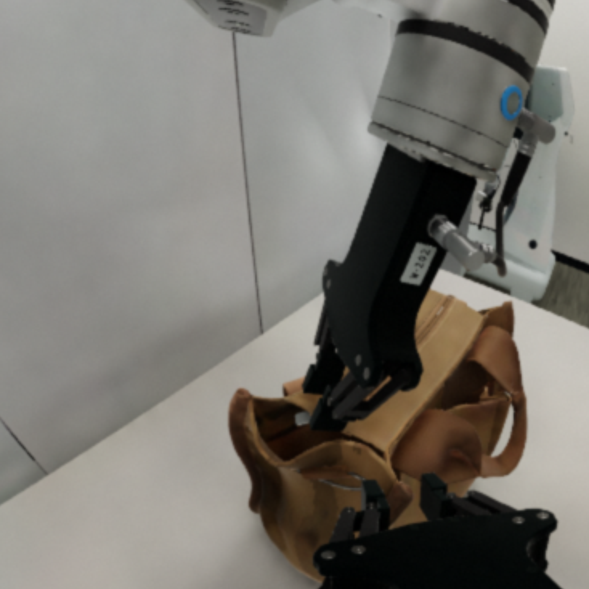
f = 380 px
When the point at (458,522) and the point at (186,341) are compared by distance to the camera, the closer is the point at (458,522).
Between the point at (79,238) and the point at (106,371), the one closer to the camera is the point at (79,238).
The camera is separated from the point at (23,573) by 9.7 inches.
Between the point at (109,490) and the point at (410,101), the lens is nearest to the point at (410,101).
The point at (109,490) and the point at (458,522) sit about 15.4 inches from each other.
The actual distance between the point at (186,341) and the point at (410,101) is close to 17.9 inches.
